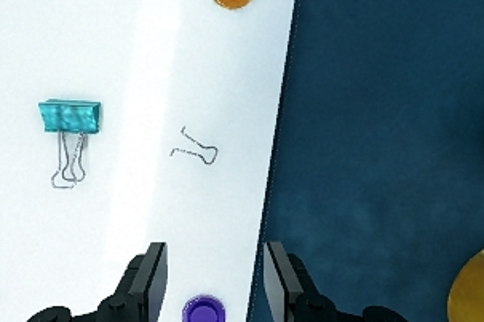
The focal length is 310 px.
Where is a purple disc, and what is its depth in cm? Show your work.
Pixel: (205, 321)
Edges: (182, 316), (225, 316)
Span in pixels = 225 - 182 = 43 px
Physical span: about 2.9 cm
Depth = focal length * physical span / span in pixels = 310 * 2.9 / 43 = 20.9 cm
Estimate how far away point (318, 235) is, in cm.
21.8
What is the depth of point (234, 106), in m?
0.200
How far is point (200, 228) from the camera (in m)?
0.209
